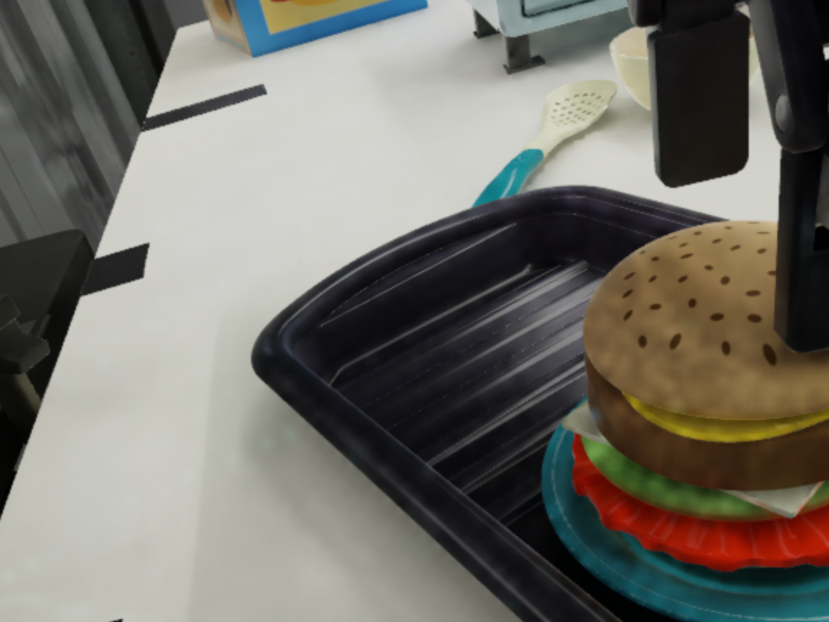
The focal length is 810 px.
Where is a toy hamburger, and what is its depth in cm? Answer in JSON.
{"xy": [723, 485], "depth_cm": 16.2}
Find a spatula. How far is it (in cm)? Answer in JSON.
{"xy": [567, 123], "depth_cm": 45.6}
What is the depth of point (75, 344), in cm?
37.3
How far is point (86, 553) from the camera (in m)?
0.249
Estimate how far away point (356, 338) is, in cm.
29.8
